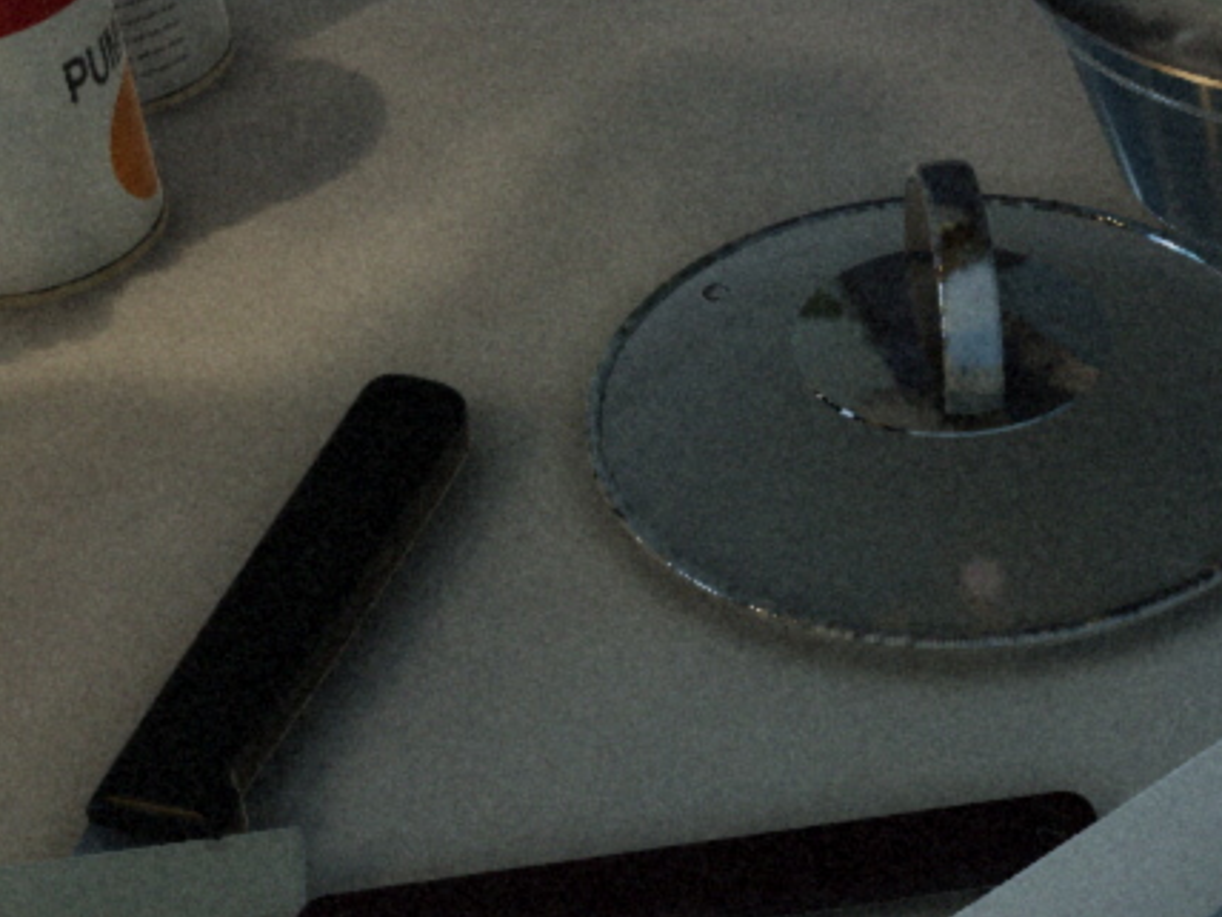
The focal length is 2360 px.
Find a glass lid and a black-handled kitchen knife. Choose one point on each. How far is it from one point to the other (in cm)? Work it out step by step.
Glass lid: at (863, 441), depth ~ 52.4 cm
Black-handled kitchen knife: at (404, 424), depth ~ 54.9 cm
Gap across the image ~ 10.6 cm
Depth gap = 54.9 - 52.4 = 2.5 cm
Distance = sqrt(gap across the image**2 + depth gap**2) = sqrt(10.6**2 + 2.5**2) = 10.9 cm
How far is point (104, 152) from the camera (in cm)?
61.8
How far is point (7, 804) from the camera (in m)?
0.488
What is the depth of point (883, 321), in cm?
54.9
